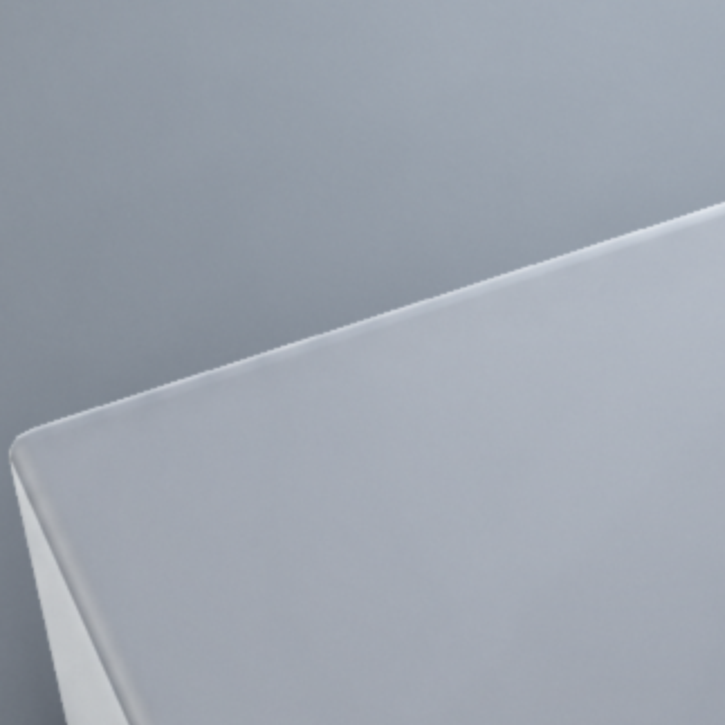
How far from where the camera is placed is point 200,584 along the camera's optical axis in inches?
15.67

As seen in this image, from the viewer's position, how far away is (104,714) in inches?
15.97

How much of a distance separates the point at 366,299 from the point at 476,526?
0.473 ft

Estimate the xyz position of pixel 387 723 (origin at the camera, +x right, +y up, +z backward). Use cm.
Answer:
(0.3, -4.6, -37.8)

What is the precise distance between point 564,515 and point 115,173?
19.6 centimetres

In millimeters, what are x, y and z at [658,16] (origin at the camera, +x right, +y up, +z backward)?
(60, 70, -597)

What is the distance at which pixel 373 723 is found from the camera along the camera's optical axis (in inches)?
14.89

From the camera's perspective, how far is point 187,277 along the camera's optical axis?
550 mm

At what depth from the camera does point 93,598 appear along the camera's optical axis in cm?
39.8

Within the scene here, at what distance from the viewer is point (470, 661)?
0.385 meters

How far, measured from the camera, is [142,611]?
1.297 ft

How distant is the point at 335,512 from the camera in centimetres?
40.6

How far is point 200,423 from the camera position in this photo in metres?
0.421

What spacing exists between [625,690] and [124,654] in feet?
0.216

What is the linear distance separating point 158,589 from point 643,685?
67 millimetres

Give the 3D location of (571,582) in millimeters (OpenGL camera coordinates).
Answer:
(28, -29, -393)
